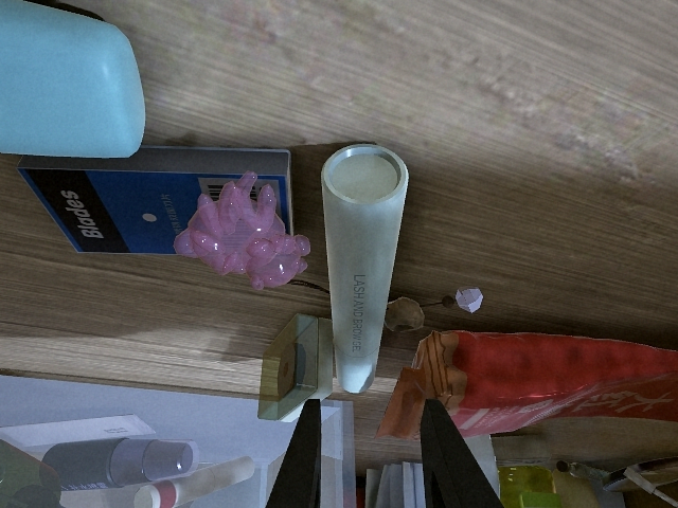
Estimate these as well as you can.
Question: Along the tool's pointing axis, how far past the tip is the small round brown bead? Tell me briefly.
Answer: 3.3 cm or so.

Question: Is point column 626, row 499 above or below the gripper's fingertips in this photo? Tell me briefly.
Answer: In the photo, point column 626, row 499 is below the gripper's fingertips.

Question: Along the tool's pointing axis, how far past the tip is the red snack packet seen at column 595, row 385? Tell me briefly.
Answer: 2.5 cm or so.

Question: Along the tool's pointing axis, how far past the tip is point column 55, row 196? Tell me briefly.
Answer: 1.7 cm or so.

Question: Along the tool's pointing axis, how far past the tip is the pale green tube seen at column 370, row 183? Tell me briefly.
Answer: 1.3 cm or so.

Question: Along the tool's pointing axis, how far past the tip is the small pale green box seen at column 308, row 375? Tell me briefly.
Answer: 2.2 cm or so.

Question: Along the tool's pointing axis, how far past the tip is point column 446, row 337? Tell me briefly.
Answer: 3.5 cm or so.

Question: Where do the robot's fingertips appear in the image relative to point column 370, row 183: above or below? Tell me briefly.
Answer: The robot's fingertips appear below point column 370, row 183 in the image.

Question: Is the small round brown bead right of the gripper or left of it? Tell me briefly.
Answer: Right, that's it.

